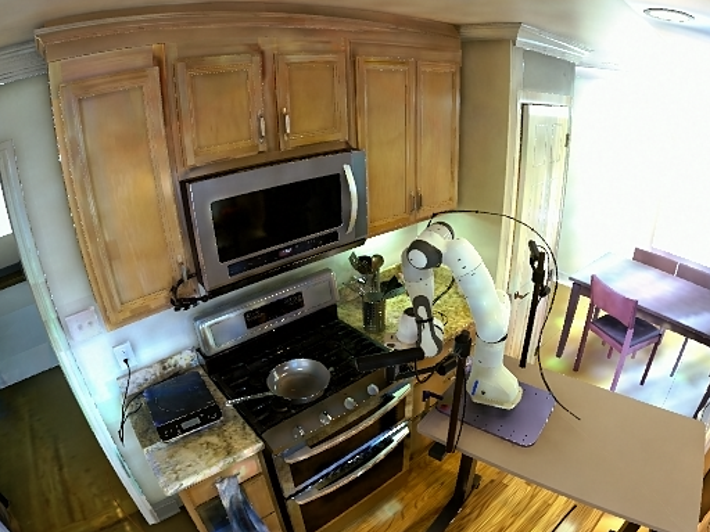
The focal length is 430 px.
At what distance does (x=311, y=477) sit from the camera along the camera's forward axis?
164.3cm

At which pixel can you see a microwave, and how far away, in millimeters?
[261,232], 1527 millimeters

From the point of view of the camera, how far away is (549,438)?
1343 mm

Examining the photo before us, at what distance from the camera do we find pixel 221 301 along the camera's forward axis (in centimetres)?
195.3

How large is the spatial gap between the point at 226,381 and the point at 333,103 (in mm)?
1302

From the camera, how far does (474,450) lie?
4.377 feet

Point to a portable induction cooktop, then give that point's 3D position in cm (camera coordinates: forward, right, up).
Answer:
[186,394], at (163.3, -70.9, -52.6)

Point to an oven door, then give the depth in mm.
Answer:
(314, 502), 1711 mm

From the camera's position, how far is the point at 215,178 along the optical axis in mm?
1348

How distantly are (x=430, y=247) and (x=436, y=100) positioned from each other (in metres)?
1.045

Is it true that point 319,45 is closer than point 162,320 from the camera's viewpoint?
Yes

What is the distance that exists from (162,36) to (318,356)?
60.09 inches

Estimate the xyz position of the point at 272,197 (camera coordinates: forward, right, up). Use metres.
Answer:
(1.514, -0.298, 0.249)

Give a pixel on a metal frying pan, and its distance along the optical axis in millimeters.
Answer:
(300, 387), 1732 millimeters

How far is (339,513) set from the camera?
187.3cm

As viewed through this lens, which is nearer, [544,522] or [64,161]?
[64,161]

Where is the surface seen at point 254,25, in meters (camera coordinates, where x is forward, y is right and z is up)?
(1.325, -0.360, 0.855)

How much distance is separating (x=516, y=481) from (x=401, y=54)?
2409 mm

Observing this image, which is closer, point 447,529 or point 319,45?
point 319,45

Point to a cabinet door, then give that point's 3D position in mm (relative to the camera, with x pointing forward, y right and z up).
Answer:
(436, 189), at (2221, 429, 412)

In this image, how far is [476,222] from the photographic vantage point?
7.613ft

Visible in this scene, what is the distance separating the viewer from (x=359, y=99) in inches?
67.51
